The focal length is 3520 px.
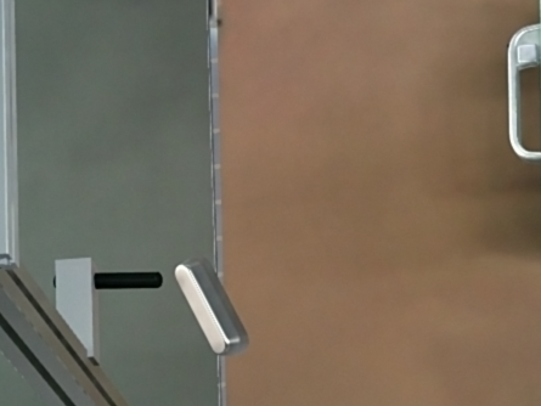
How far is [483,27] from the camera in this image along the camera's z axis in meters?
3.754

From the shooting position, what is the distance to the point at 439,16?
148.22 inches

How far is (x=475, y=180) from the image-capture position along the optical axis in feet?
12.160

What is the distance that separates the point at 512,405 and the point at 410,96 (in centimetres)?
35.6

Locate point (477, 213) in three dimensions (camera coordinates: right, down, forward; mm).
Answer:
(217, 11, 3696)

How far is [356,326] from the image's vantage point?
3678 millimetres

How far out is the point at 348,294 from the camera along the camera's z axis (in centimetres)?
368.9

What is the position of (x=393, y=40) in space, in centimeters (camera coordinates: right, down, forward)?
(13.1, -17.4, 376.4)

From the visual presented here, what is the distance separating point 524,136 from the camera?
3713mm

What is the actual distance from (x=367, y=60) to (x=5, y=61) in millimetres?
1303

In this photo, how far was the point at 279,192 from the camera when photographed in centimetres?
373.2

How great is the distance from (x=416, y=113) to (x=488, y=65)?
9.3 centimetres

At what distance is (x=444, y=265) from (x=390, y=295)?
0.212 feet

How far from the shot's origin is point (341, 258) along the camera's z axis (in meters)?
3.702

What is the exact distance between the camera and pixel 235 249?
3.721 metres

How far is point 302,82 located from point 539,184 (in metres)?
0.280

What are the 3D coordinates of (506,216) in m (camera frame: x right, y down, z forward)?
(0.247, 0.015, 3.690)

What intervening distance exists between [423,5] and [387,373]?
0.407 m
